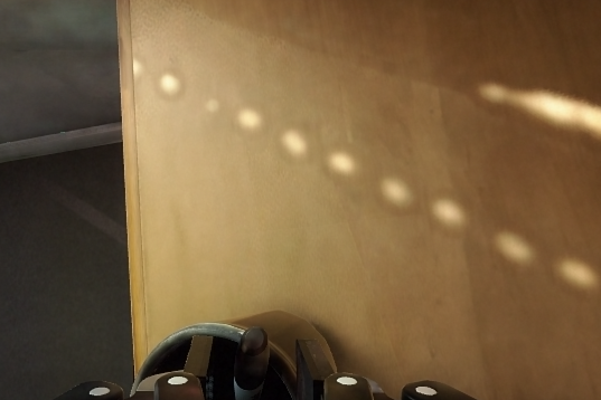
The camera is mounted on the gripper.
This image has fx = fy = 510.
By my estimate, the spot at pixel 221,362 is 0.275 metres from the camera.
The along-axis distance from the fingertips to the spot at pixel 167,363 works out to 0.046 metres.
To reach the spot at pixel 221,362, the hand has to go left.
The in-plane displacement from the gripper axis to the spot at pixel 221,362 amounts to 0.015 metres left and 0.037 metres down.
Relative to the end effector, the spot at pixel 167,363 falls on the left.
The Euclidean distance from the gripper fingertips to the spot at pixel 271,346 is 0.021 metres.
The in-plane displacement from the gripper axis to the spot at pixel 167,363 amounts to 0.036 metres left and 0.017 metres down.
